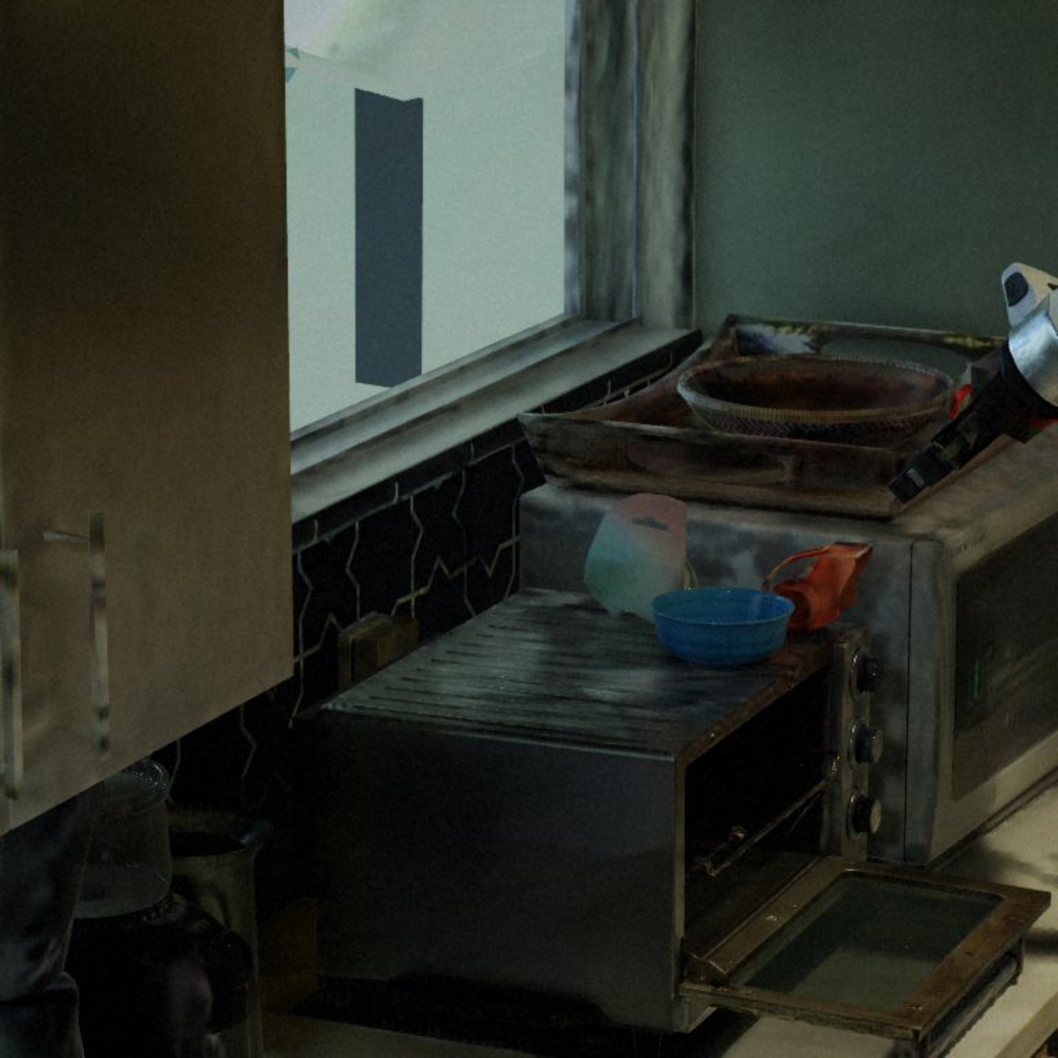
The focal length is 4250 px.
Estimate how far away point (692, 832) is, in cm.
352.7
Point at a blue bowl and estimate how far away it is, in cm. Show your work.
Location: (729, 616)
Endpoints: (655, 626), (787, 626)
Span in the image = 787 - 655 = 132 px
Actual span: about 10.5 cm
Depth = focal length * actual span / span in the image = 4250 * 10.5 / 132 = 338.1 cm
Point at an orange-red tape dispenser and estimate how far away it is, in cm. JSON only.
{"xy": [834, 583], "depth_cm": 344.2}
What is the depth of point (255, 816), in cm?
321.9
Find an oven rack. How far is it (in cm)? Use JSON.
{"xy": [766, 830], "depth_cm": 329.5}
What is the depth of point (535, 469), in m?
3.95
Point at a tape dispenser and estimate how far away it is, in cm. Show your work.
Location: (657, 557)
Endpoints: (629, 496), (646, 619)
Span in the image = sqrt((646 - 629)^2 + (619 - 496)^2) = 124 px
Actual span: about 10.3 cm
Depth = focal length * actual span / span in the image = 4250 * 10.3 / 124 = 353.0 cm
